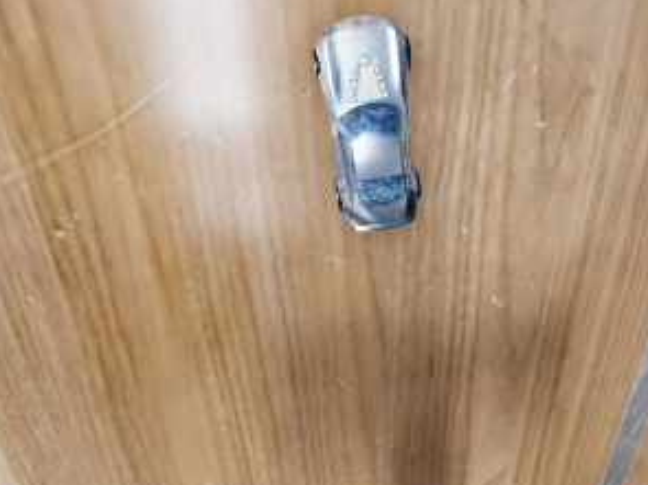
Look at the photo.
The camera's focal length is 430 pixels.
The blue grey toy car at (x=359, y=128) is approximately 2.9 cm in width.
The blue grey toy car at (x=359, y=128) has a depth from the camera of 15.2 cm.
